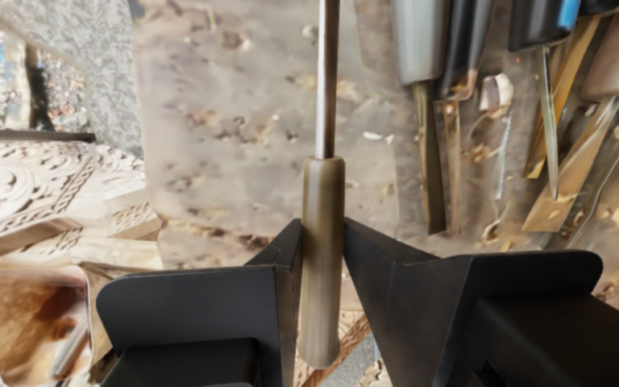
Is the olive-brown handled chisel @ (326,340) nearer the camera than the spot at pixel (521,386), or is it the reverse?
The spot at pixel (521,386) is closest.

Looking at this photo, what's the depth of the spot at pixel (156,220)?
I'd estimate 86.8 cm.

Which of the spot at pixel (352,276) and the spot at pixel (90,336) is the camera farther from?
The spot at pixel (90,336) is the farther one.

